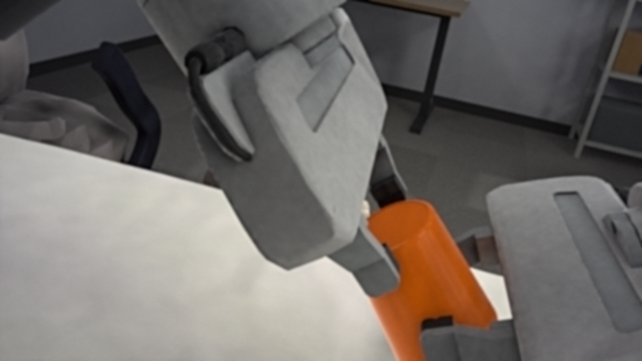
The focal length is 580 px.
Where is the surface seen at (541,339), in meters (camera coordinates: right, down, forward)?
(0.095, 0.068, 0.248)

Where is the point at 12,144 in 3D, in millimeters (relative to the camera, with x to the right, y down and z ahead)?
(-430, -51, 806)

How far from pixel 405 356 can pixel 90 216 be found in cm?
46.7

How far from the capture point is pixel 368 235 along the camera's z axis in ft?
0.829

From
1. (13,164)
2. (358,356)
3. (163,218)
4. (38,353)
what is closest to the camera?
(38,353)

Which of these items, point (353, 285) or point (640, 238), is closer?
point (640, 238)

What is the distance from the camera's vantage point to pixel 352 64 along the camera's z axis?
1.166ft

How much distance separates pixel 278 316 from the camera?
0.550 meters

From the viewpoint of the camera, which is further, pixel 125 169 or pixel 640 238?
pixel 125 169

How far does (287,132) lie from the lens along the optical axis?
0.670 ft

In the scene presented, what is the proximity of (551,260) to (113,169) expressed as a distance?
627 mm

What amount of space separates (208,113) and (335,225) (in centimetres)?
6.0

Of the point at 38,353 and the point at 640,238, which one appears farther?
the point at 38,353

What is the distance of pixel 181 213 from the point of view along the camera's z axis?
0.702m

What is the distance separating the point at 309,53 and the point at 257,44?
0.091 feet

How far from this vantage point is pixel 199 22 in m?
0.246

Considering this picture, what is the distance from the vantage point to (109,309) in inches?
20.59

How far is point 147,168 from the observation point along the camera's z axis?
1.192m

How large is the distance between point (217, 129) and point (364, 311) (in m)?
0.417

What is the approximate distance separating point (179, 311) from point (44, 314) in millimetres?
114

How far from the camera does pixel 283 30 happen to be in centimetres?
24.6

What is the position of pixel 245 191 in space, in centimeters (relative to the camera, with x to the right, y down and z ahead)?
(-2.8, 0.4, 21.1)

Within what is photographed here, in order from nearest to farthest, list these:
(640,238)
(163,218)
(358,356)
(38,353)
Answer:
(640,238)
(38,353)
(358,356)
(163,218)
